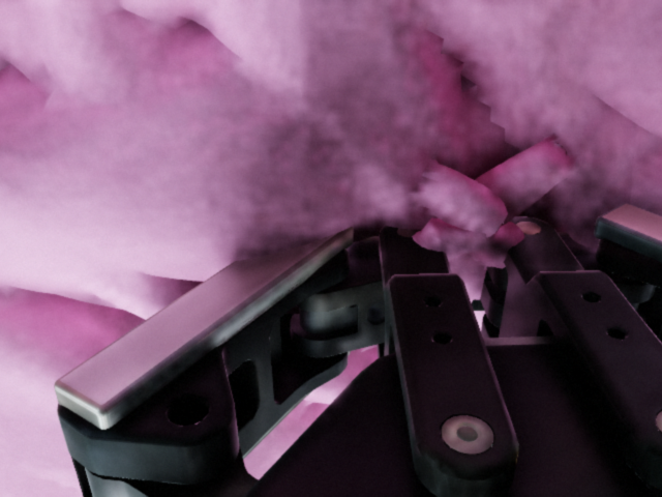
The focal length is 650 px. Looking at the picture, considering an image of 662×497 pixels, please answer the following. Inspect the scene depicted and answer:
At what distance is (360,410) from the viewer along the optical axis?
0.088 meters

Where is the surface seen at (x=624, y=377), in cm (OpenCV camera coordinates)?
(3.8, 1.6, 8.3)

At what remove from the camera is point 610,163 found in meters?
0.128

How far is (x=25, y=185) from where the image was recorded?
10.2 cm

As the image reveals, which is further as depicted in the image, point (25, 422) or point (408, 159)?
point (25, 422)

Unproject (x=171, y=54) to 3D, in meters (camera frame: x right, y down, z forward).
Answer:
(-0.025, -0.030, 0.101)

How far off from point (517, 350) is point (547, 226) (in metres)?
0.038

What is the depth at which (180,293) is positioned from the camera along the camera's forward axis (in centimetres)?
12.1

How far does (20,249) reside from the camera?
11.1 cm

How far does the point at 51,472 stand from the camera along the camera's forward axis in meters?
0.143

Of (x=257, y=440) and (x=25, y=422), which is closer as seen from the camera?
(x=257, y=440)

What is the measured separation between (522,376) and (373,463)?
27mm

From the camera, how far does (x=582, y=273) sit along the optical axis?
105 millimetres

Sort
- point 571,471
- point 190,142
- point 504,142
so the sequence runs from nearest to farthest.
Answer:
point 571,471 < point 190,142 < point 504,142

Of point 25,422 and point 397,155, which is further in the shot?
point 25,422

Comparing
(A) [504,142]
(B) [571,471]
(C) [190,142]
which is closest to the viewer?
(B) [571,471]

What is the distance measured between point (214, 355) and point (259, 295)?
13 millimetres

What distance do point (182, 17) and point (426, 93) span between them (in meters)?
0.042

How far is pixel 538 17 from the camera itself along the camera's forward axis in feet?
0.341

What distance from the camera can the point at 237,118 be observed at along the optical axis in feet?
0.327

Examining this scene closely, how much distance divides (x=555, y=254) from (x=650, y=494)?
0.051 meters

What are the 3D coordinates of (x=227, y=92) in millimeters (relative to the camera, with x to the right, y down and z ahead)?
(-16, -24, 99)

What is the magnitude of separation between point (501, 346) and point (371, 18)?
53 millimetres
